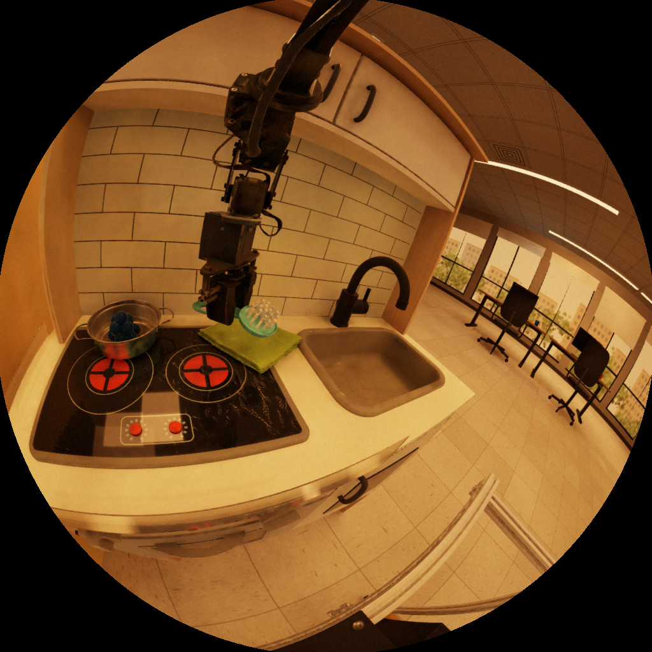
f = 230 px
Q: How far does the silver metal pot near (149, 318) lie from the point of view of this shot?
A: 236 millimetres
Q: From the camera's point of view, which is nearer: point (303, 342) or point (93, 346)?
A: point (93, 346)
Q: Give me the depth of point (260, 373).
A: 242 millimetres
